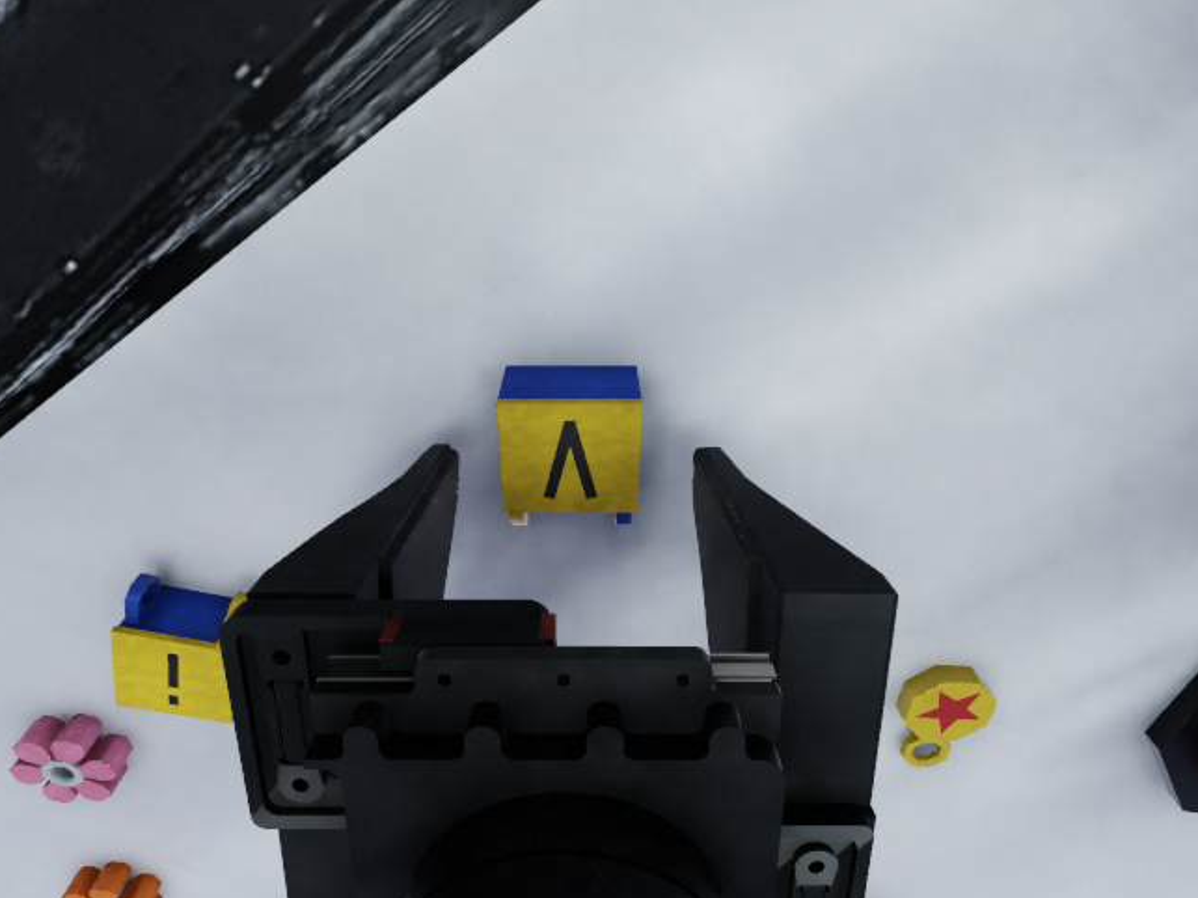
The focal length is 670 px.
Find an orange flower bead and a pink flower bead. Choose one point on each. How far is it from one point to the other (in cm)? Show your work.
Orange flower bead: pixel (92, 889), depth ≈ 33.3 cm
Pink flower bead: pixel (77, 755), depth ≈ 28.7 cm
Offset in the image plane ≈ 9.7 cm
Depth offset = 33.3 - 28.7 = 4.6 cm
Straight-line distance = √(offset in the image plane² + depth offset²) = √(9.7² + 4.6²) = 10.7 cm
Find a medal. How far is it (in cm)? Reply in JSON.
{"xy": [952, 716], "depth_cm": 28.3}
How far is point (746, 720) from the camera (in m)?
0.115
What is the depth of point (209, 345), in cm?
21.7
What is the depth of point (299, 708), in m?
0.128
